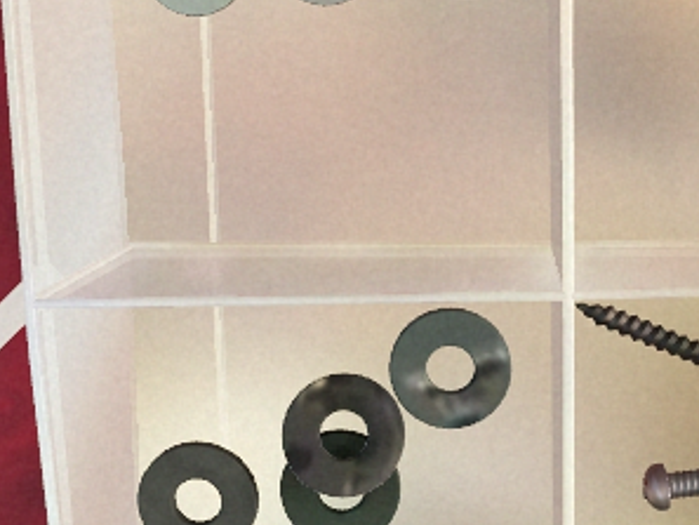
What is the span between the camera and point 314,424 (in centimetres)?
15.8

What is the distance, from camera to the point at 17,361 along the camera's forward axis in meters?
0.17

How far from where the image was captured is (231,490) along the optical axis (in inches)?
6.39

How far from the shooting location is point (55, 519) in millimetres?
141

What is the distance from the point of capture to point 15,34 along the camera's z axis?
13.2 centimetres

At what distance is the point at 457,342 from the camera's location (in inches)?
6.12

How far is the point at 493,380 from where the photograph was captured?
0.16 metres

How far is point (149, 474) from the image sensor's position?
16.3 cm
